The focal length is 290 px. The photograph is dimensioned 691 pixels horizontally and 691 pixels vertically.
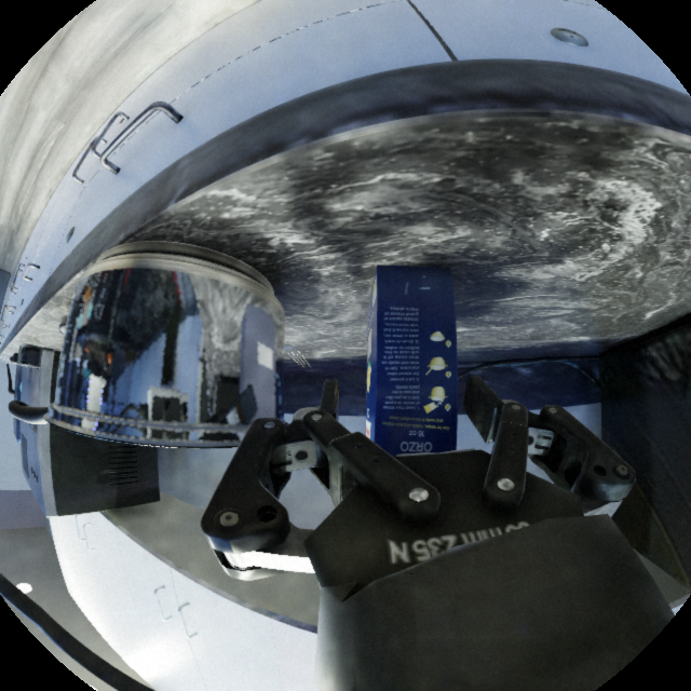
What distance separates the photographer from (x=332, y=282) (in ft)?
0.622

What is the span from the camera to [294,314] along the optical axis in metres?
0.258

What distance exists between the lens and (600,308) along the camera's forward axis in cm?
20.7

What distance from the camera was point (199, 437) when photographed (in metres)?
0.110

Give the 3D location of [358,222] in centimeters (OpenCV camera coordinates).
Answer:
(0.6, -5.5, 12.4)

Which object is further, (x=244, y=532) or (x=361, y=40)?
(x=361, y=40)

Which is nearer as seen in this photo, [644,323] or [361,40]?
[361,40]

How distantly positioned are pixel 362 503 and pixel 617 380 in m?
0.552

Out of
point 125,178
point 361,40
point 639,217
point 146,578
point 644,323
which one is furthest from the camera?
point 146,578

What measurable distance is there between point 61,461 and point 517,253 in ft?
2.913

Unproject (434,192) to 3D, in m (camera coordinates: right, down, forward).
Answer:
(0.035, -0.060, 0.100)

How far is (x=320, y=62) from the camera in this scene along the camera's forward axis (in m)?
0.109

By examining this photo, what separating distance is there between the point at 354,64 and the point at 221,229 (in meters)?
0.109

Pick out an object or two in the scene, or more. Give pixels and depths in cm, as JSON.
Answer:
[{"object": "blue pasta box", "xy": [408, 342], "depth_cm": 15.3}, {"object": "silver pan", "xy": [158, 312], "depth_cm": 11.2}]

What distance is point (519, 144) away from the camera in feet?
0.224

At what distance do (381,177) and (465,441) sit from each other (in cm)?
61.0

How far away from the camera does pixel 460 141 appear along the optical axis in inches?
2.89

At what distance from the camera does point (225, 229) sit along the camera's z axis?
124 mm
